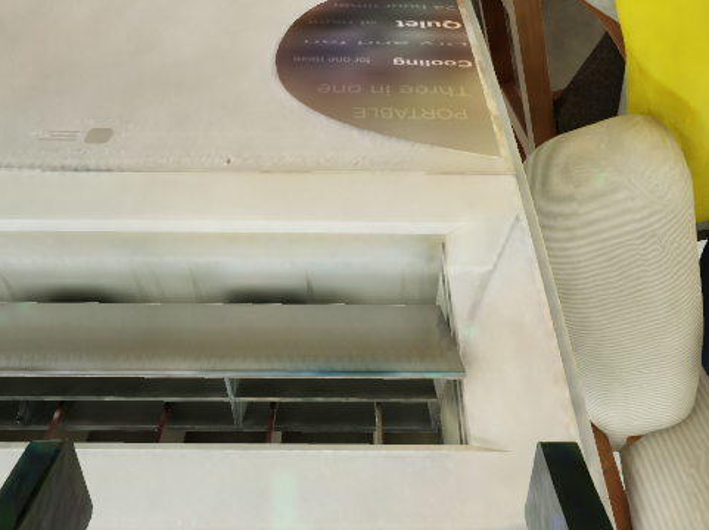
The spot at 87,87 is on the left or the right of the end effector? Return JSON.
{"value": "left"}

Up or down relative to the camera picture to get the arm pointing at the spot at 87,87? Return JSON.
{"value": "up"}

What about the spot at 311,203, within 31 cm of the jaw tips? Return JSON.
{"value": true}

